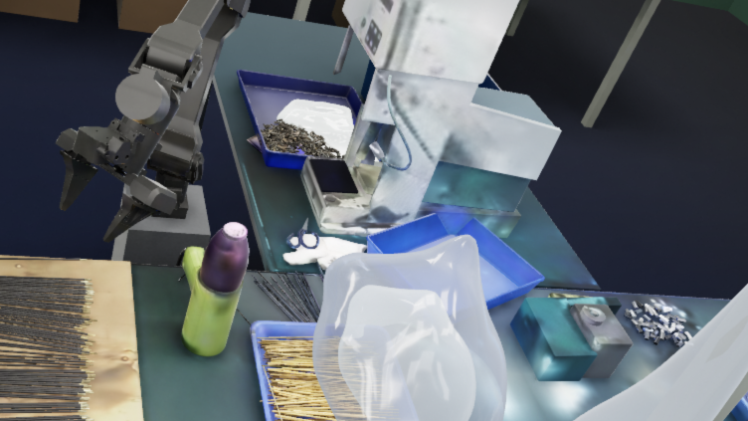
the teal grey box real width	0.18 m.
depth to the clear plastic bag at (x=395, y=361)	1.09 m.
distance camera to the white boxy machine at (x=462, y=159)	1.48 m.
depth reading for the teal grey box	1.35 m.
